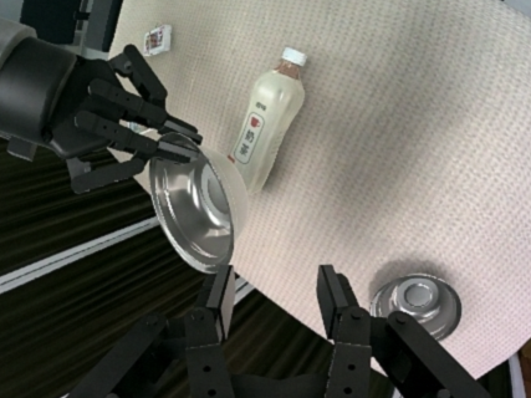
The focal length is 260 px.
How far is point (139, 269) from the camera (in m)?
0.800
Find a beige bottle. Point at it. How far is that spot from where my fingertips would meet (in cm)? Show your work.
Where the fingertips would meet: at (276, 283), depth ≈ 13.5 cm
Beige bottle: at (263, 139), depth ≈ 33.6 cm
Forward = object depth - fingertip depth = 33.6 - 13.5 = 20.1 cm
Right of the fingertips ≈ -1.4 cm
Down from the fingertips ≈ -11.5 cm
Straight-line distance = sqrt(forward^2 + right^2 + down^2) = sqrt(20.1^2 + (-1.4)^2 + (-11.5)^2) = 23.2 cm
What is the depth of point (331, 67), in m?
0.315
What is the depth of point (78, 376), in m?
0.348
